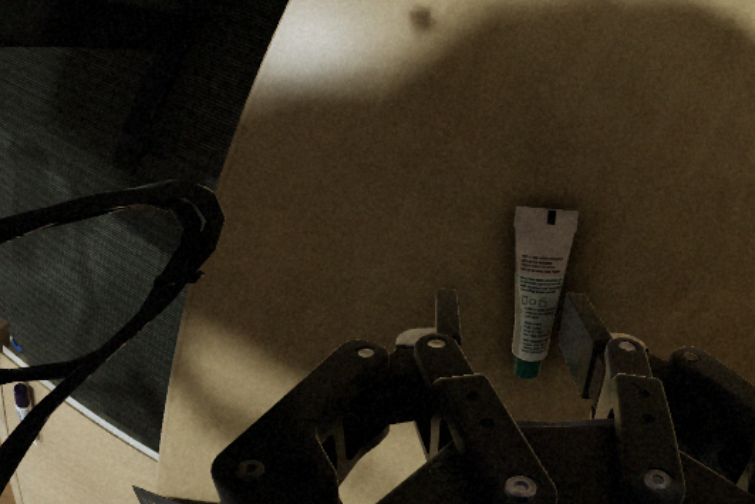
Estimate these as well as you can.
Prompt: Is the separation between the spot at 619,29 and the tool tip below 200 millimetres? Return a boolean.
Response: True

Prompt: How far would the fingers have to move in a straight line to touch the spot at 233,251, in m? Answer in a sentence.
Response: The gap from the gripper tips to the spot at 233,251 is around 0.12 metres.

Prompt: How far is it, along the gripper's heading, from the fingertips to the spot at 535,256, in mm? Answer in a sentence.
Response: Along where the gripper points, the separation between its tips and the spot at 535,256 is 7 millimetres.

